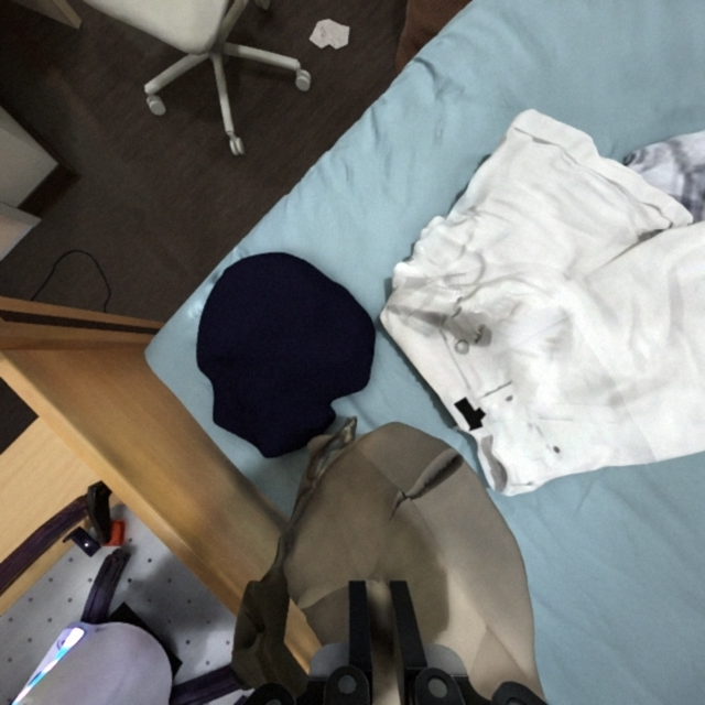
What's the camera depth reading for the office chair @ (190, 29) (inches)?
33.5

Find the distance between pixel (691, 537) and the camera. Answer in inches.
18.5

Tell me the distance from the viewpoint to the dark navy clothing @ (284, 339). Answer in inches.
15.1

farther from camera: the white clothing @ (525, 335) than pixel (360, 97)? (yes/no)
No

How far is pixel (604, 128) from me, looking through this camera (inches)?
18.4

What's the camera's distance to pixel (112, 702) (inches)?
12.9

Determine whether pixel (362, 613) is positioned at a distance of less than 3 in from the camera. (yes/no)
No

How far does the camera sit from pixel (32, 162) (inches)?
44.7

